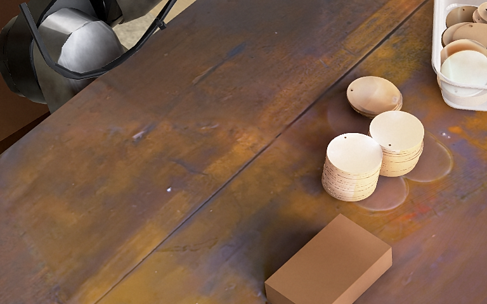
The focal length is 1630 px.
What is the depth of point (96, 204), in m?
1.411
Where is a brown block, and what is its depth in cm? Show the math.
Pixel: (333, 251)
Edges: (303, 245), (354, 301)
Span in pixels = sqrt((354 - 303)^2 + (301 - 245)^2) = 76 px
Physical span: about 6.2 cm
Distance = focal length * physical span / span in pixels = 1630 * 6.2 / 76 = 133.0 cm
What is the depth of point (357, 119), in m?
1.495
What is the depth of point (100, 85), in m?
1.510
